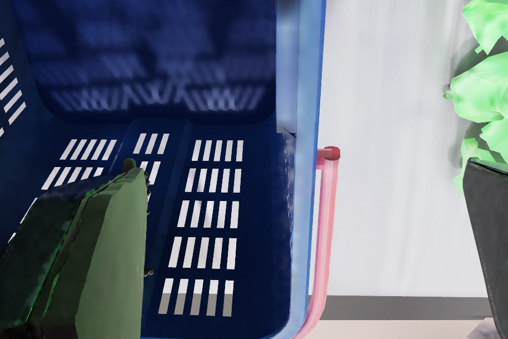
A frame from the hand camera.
Query: Relative to the hand, does point <153, 236> fall on the left or right?
Result: left
Query: What advance is still needed to bring the fingertips level with the blue basket at pixel <122, 64> in centimetres? Just the number.
Result: 19.3
Query: Determine the axial distance between the fingertips and point <295, 124>. Answer in centimetres. Just the number.
Result: 3.7
Query: Estimate the left/right move needed to align the gripper with the blue basket at pixel <122, 64>. Answer in centimetres. Just the number. Positive means right.
Result: -7.7
Query: How far sideways must you move the gripper to be aligned with point <219, 21> in centimetres? Just the number. Positive means right.
Result: -2.4
Query: What distance separates point <153, 236> from the camera in centimetres? Just the number.
Result: 24.2
Query: How much approach distance remains between the fingertips and point <219, 21> in centimetres? Just the number.
Result: 18.6
